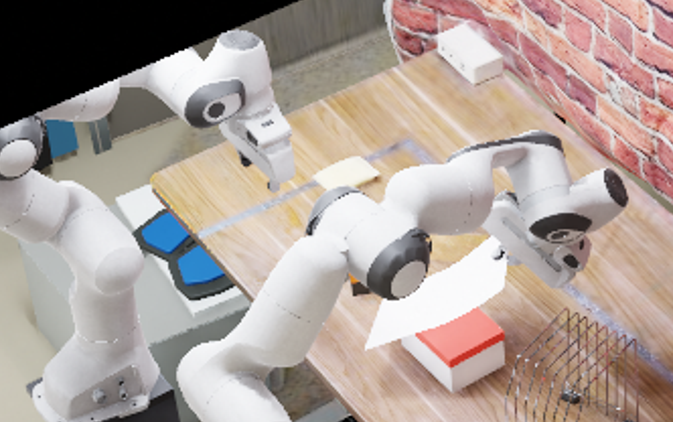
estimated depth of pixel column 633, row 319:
451 centimetres.
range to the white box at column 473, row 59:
506 centimetres.
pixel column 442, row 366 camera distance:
440 centimetres.
